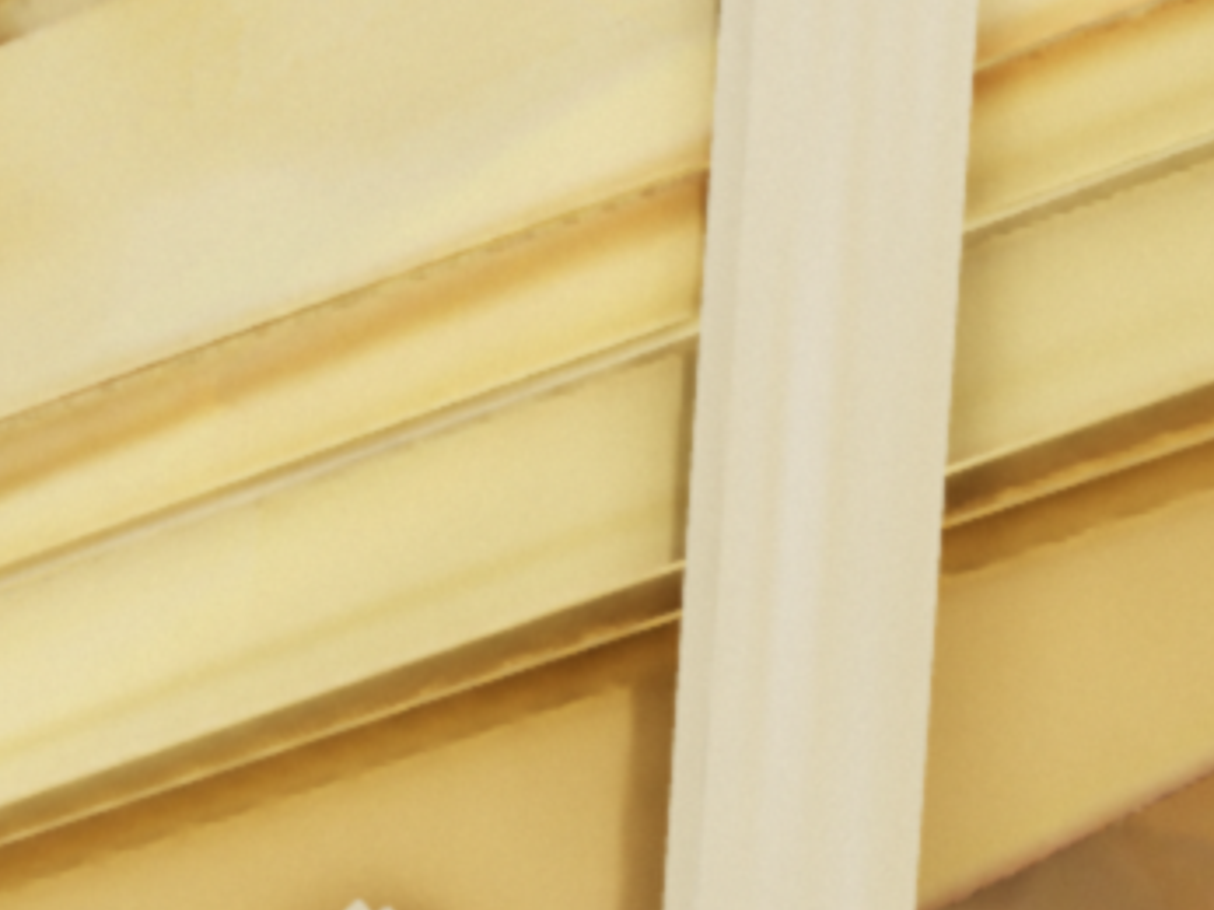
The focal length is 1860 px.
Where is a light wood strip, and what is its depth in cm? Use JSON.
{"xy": [795, 533], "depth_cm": 17.8}
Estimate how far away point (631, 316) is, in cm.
19.1
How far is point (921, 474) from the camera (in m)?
0.17
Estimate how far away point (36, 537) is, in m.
0.20
